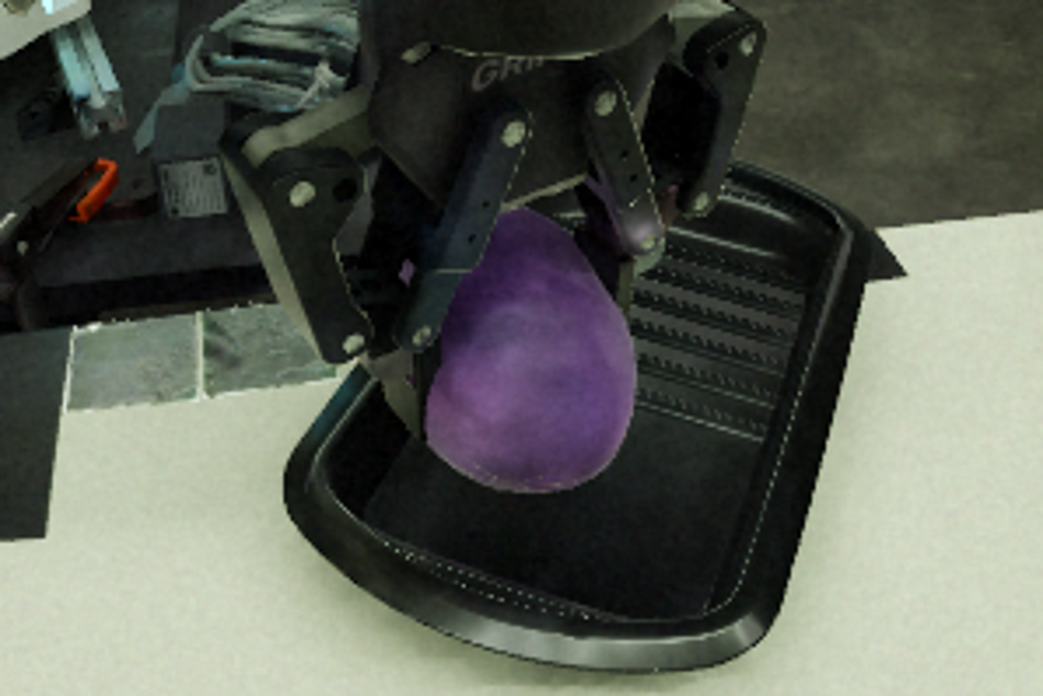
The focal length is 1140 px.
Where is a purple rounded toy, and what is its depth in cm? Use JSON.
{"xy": [509, 396], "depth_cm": 28.3}
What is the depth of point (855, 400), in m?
0.399
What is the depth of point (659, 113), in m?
0.308
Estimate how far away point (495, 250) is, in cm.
30.2
